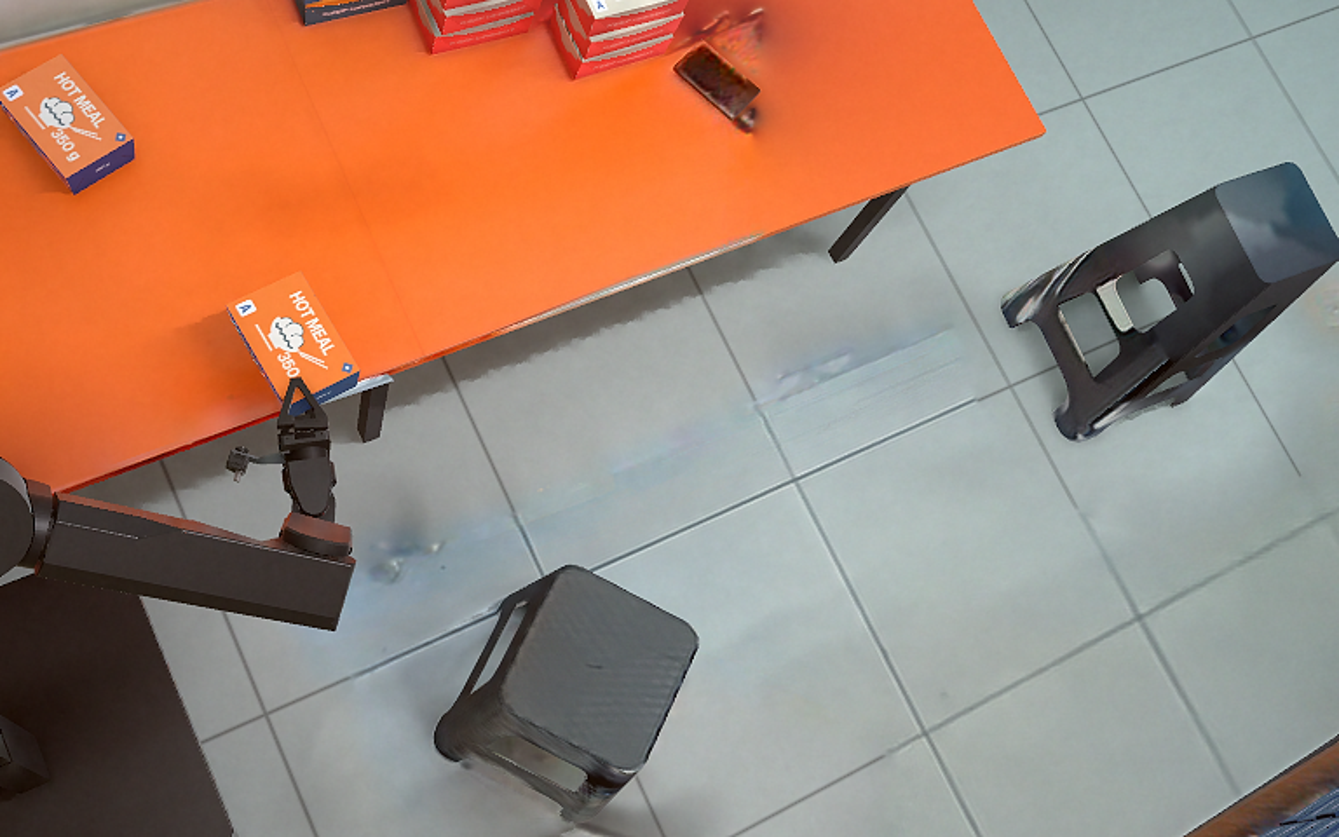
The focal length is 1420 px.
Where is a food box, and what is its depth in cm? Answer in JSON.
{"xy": [283, 309], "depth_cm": 198.1}
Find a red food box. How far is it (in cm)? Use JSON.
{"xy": [570, 54], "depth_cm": 234.9}
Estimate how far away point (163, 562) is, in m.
1.53
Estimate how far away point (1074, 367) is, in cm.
321.3
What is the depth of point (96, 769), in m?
2.36
